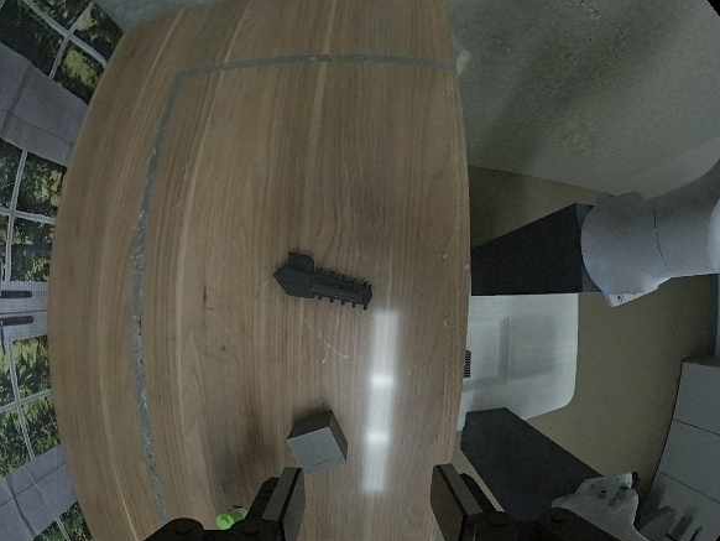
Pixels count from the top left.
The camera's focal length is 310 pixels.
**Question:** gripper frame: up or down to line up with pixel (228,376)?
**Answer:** down

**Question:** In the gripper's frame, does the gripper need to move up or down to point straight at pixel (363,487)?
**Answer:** down

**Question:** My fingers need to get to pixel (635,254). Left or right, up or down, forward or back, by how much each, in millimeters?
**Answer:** 358 right, 126 up, 173 forward

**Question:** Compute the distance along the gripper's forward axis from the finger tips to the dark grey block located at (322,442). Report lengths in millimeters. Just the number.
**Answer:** 217

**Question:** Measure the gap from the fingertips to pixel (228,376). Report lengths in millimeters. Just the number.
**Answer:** 325

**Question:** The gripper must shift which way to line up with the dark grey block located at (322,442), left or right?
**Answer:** left

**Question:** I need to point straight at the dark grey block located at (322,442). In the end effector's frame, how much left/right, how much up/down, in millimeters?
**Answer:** 41 left, 86 down

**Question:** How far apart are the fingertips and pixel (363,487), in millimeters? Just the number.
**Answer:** 332

